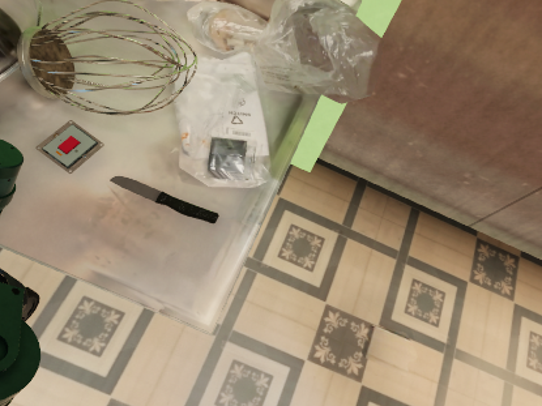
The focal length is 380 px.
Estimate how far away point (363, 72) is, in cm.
81.4
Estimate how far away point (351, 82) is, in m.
0.82
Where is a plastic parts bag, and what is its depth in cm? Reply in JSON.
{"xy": [209, 136], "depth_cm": 78.4}
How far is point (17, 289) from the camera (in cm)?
25.4
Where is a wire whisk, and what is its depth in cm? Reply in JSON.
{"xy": [48, 76], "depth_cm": 69.5}
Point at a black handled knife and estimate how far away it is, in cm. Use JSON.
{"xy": [184, 209], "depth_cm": 71.1}
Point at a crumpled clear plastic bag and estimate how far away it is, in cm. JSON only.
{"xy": [331, 65], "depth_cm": 80.9}
